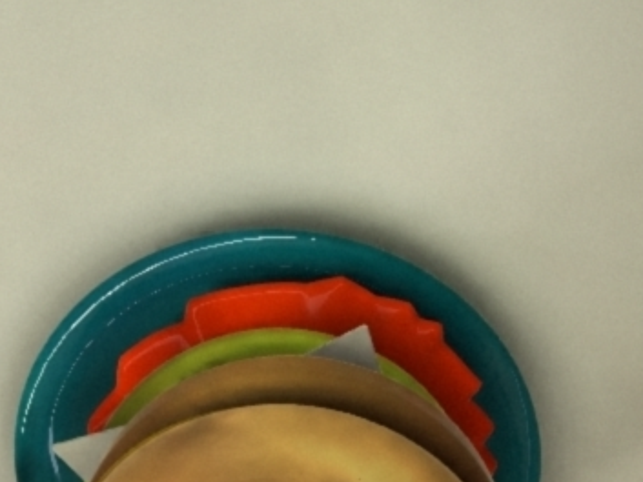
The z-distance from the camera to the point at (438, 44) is 155 mm.
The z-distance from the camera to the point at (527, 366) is 176 mm.
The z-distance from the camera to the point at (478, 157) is 162 mm.
